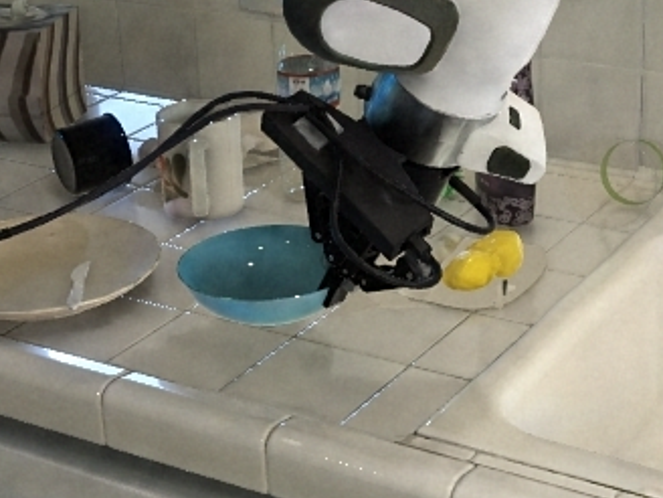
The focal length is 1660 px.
Prompt: depth of the spot at (9, 112)
[m] Roughly is fine. Format: JSON
Response: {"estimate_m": 1.9}

Prompt: How far is the blue bowl @ (239, 270) from the striped tissue box @ (19, 59), in m? Roughly is fine. Format: JSON
Response: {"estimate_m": 0.6}

Prompt: Distance of the blue bowl @ (239, 270) from the lens, in m? Roughly is fine. Format: JSON
Response: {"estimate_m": 1.4}

Prompt: What's the depth of the striped tissue box @ (19, 59) in this frame, in m? Roughly is fine. Format: JSON
Response: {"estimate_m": 1.8}

